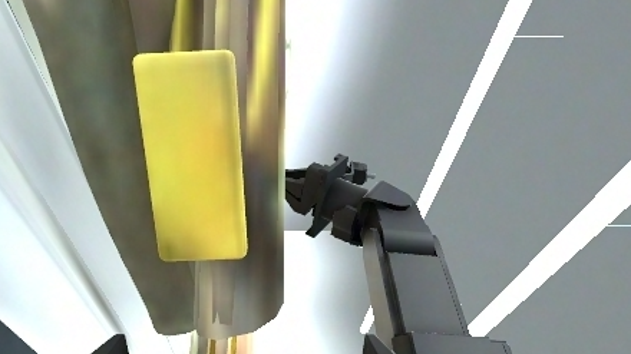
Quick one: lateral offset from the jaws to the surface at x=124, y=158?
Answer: Left: 8.4 centimeters.
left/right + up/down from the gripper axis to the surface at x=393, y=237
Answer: Right: 14.6 centimeters / down: 15.6 centimeters.
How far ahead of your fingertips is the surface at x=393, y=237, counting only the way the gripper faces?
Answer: ~32.1 centimeters.
